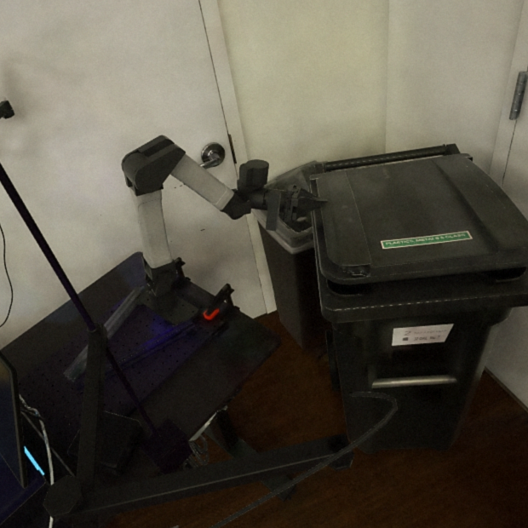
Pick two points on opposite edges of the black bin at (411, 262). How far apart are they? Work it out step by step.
True size ≈ 97.7 cm
Edges: (416, 149), (449, 447)
Size in pixels = √((449 - 416)² + (447 - 149)²) = 300 px
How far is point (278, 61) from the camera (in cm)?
151.5
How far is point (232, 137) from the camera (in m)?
1.600
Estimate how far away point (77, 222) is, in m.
1.575
